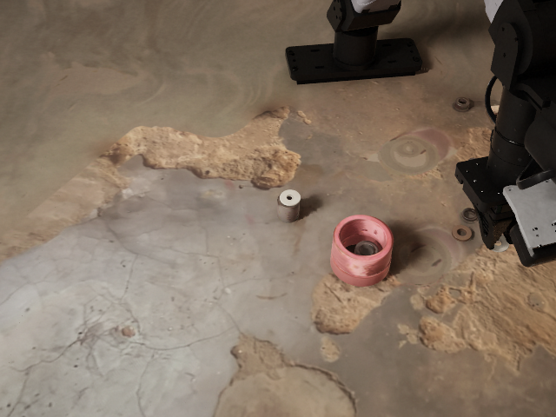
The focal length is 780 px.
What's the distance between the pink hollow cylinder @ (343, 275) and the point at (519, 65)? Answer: Approx. 343 mm.
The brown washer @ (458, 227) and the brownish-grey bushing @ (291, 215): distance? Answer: Approx. 209 mm.
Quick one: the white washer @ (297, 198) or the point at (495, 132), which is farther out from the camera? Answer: The white washer @ (297, 198).
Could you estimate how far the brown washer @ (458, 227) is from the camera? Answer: Approx. 978 mm.
